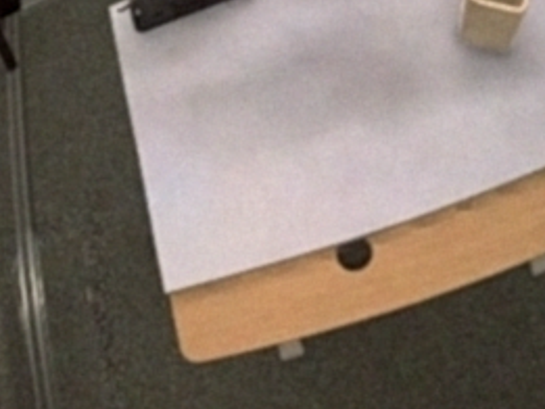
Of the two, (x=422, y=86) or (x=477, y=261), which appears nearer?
(x=477, y=261)

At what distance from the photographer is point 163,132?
2.423 feet

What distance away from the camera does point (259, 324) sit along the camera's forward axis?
667 mm

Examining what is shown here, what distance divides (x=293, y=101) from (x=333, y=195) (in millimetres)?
145

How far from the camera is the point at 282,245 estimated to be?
66.9 centimetres

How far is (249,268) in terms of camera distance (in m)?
0.667

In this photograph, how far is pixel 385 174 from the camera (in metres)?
0.673

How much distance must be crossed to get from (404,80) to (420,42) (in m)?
0.067

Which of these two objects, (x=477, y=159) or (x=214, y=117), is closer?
(x=477, y=159)

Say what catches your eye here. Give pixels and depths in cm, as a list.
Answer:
- beige square cup (500,28): 62.9 cm

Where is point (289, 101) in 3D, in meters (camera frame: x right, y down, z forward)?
(0.025, -0.142, 0.722)

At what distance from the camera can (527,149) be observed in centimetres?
64.8

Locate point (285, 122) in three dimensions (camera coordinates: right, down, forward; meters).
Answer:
(0.018, -0.111, 0.715)

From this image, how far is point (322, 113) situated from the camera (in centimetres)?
70.9

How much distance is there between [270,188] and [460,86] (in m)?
0.298

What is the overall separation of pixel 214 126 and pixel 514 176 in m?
0.416

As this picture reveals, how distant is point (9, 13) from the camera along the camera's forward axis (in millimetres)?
1702
